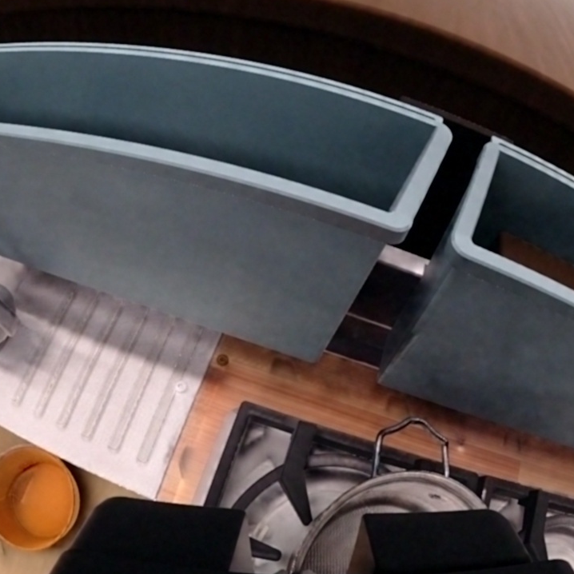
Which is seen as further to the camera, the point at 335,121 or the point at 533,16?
the point at 533,16

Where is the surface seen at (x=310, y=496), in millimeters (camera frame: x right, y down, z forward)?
(12, 103, 191)

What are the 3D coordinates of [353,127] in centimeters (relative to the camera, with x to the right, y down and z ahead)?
(1.9, -4.7, 11.7)

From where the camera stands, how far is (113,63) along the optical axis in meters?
0.119

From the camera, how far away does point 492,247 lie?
0.420 feet

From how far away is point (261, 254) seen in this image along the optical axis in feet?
0.406

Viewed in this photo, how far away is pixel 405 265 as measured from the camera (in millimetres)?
167

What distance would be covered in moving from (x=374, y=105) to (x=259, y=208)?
0.044m

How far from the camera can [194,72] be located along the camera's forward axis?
0.381 ft

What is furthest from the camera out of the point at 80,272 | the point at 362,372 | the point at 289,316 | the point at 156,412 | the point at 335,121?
the point at 362,372

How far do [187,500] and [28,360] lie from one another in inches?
5.18

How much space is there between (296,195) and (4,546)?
1.136ft

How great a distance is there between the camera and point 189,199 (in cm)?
11.0

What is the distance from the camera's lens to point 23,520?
0.817ft

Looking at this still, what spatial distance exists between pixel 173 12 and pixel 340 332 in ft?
0.776

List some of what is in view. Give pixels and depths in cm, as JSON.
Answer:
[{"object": "orange cup", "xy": [37, 494], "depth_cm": 26.3}]

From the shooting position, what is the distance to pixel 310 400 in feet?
0.762

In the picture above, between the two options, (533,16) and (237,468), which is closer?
(237,468)
